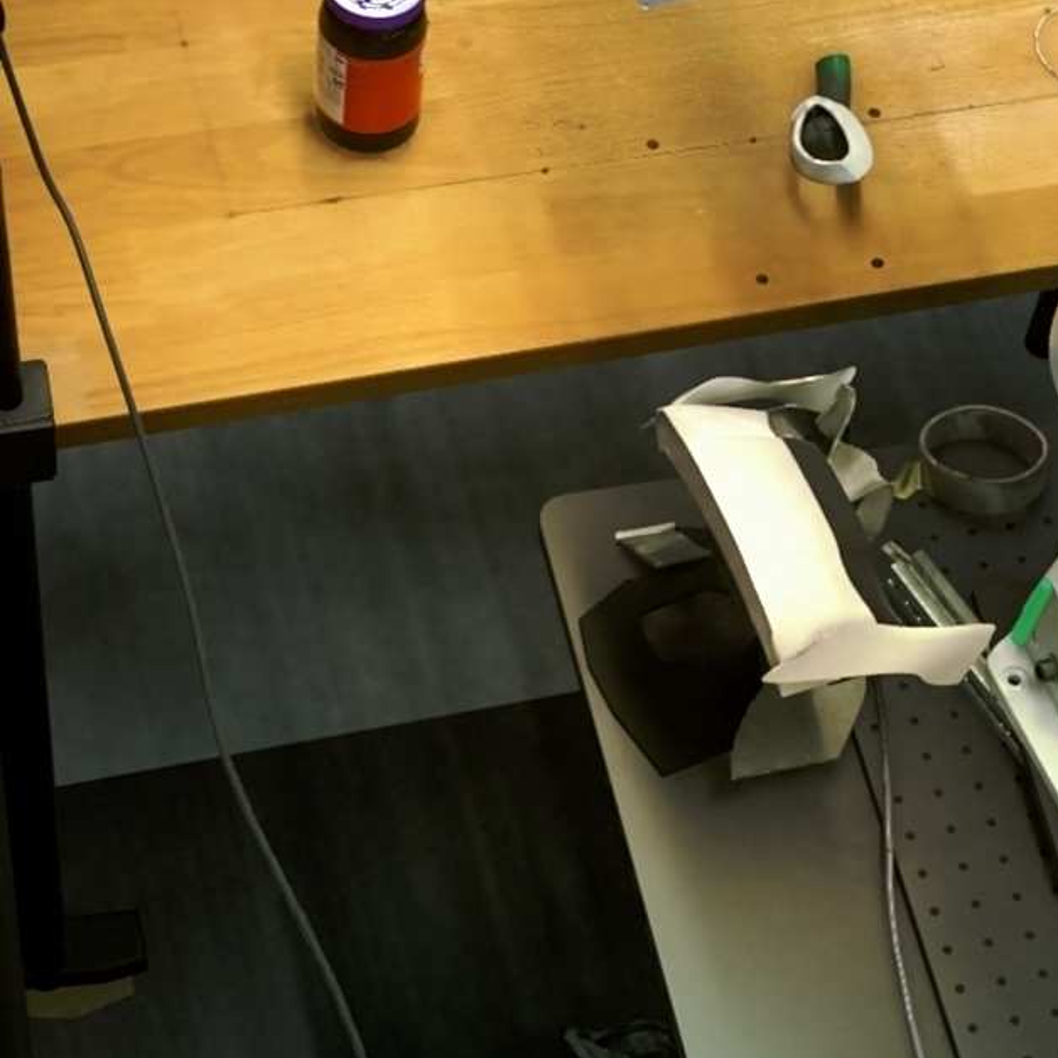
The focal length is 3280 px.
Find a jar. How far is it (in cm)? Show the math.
Position in the image: (353, 113)
Edge pixels: (314, 72), (423, 82)
Apparent size = sqrt((423 - 314)**2 + (82 - 72)**2) = 109 px
Physical size ~ 7.1 cm
Distance from the camera = focal length * physical size / apparent size = 3280 * 7.1 / 109 = 213.7 cm
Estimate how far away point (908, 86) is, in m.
2.27
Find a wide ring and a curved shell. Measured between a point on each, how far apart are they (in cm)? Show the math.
Wide ring: at (1009, 431), depth ~ 210.8 cm
Curved shell: at (761, 520), depth ~ 179.0 cm
Difference across the image ~ 18.1 cm
Depth difference = 210.8 - 179.0 = 31.8 cm
Straight-line distance = sqrt(difference across the image**2 + depth difference**2) = sqrt(18.1**2 + 31.8**2) = 36.6 cm
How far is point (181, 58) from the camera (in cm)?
221.0
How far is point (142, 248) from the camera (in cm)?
211.6
